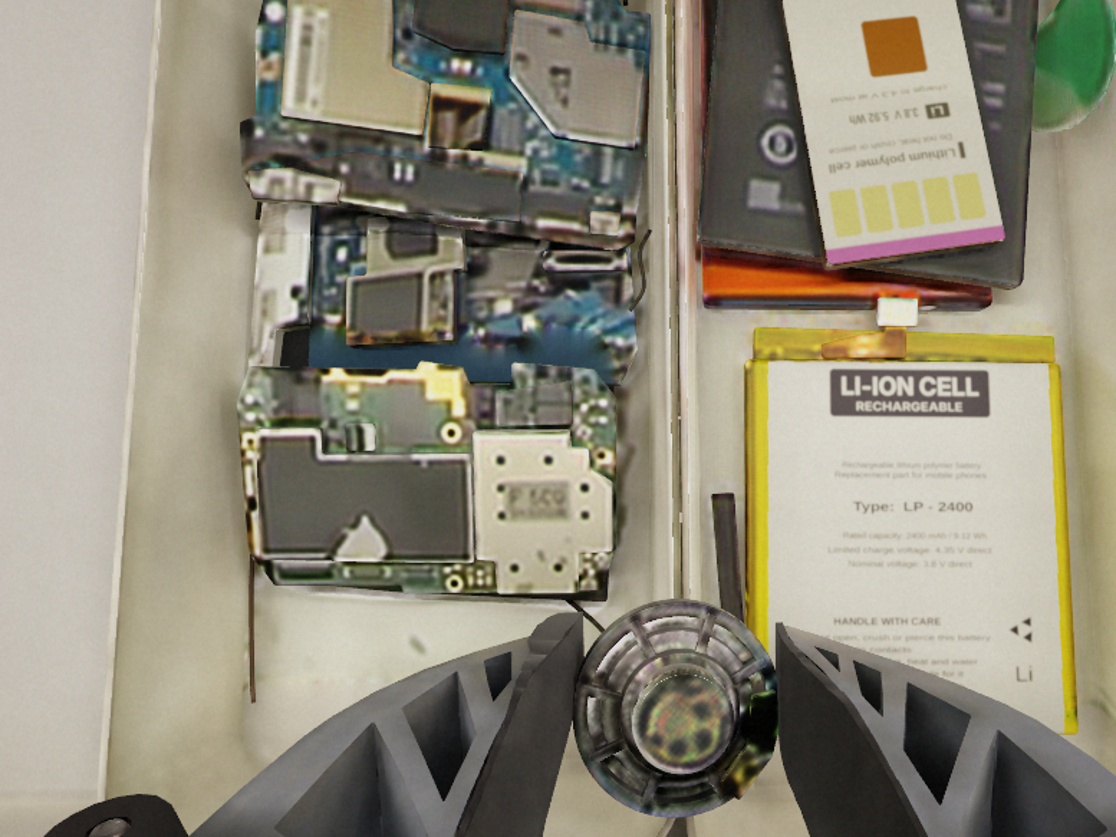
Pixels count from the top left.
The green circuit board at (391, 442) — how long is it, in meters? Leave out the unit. 0.068
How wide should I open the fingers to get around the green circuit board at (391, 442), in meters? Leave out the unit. 0.044
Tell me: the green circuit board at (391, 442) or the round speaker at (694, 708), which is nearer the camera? round speaker
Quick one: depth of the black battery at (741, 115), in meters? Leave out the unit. 0.167
